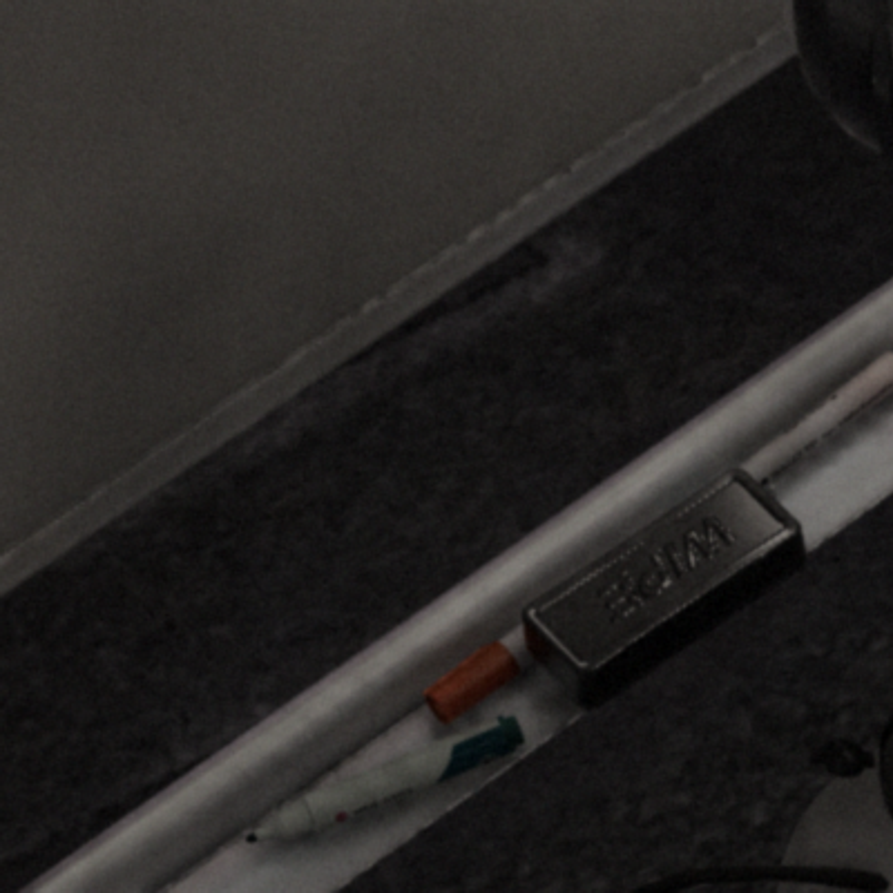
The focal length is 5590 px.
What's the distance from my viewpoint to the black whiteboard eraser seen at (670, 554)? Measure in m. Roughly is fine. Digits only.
2.5
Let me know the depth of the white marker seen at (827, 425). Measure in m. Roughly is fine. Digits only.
2.6
